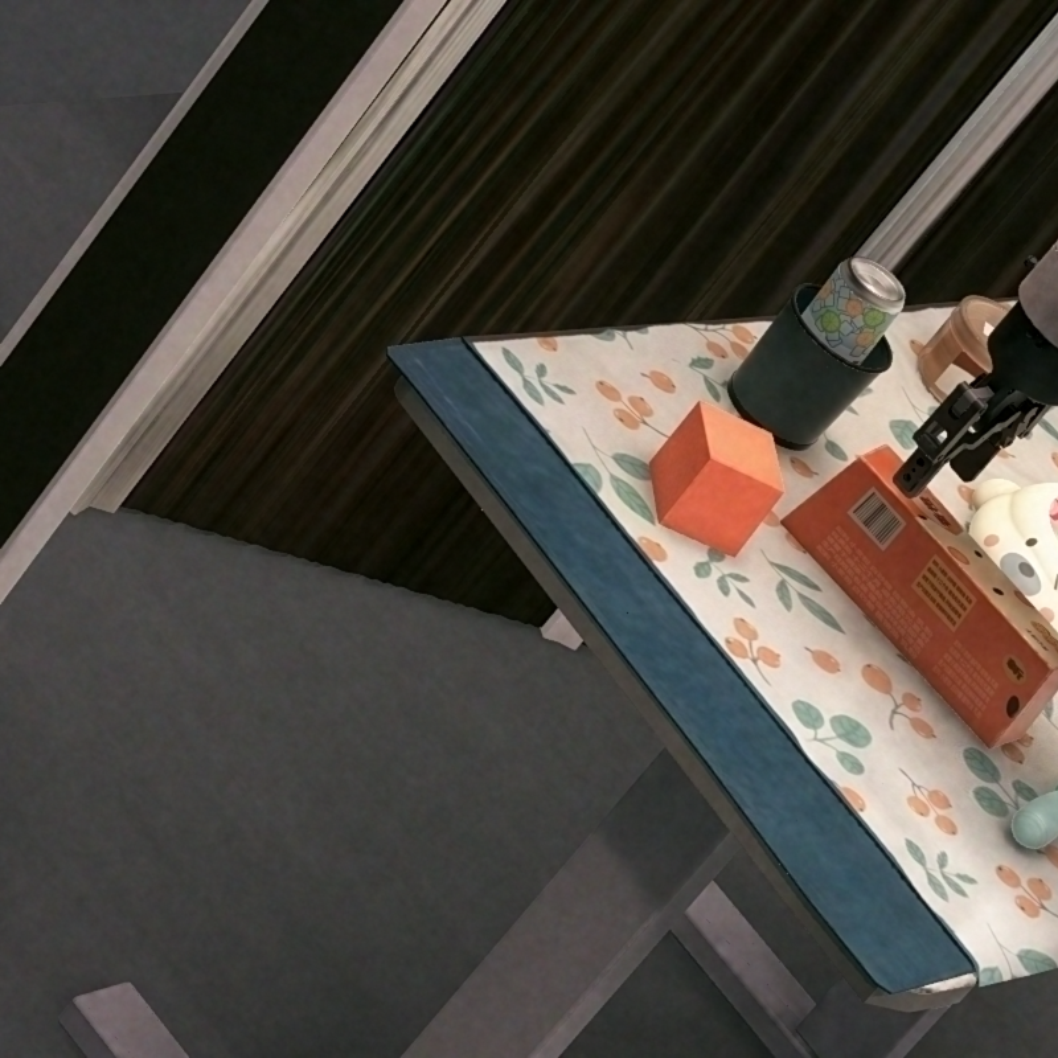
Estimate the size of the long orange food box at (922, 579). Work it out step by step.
Actual size ≈ 22.8 cm
Edges: (830, 480), (1042, 709)
Size in pixels = sqrt((1042 - 830)^2 + (709 - 480)^2) = 312 px
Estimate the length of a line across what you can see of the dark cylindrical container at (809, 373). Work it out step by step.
Actual size ≈ 8.3 cm
Edges: (762, 335), (849, 405)
Size in pixels = sqrt((849 - 762)^2 + (405 - 335)^2) = 112 px
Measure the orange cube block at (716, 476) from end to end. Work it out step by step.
Actual size ≈ 9.6 cm
Edges: (689, 536), (743, 420)
Size in pixels = sqrt((743 - 689)^2 + (536 - 420)^2) = 128 px
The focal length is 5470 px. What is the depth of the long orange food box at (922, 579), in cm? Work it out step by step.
Depth = focal length * actual size / size in pixels = 5470 * 22.8 / 312 = 399.7 cm
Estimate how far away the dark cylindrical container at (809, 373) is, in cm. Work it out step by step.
Depth = focal length * actual size / size in pixels = 5470 * 8.3 / 112 = 405.4 cm
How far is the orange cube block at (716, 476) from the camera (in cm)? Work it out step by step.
Depth = focal length * actual size / size in pixels = 5470 * 9.6 / 128 = 410.2 cm
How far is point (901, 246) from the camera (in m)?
4.916
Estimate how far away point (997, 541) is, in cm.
414.3
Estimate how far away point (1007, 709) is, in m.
3.946
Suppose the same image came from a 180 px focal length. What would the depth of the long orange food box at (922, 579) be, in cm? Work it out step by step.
Depth = focal length * actual size / size in pixels = 180 * 22.8 / 312 = 13.2 cm
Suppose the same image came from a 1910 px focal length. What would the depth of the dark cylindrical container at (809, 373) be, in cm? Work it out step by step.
Depth = focal length * actual size / size in pixels = 1910 * 8.3 / 112 = 141.5 cm
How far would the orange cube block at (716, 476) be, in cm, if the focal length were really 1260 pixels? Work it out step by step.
Depth = focal length * actual size / size in pixels = 1260 * 9.6 / 128 = 94.5 cm
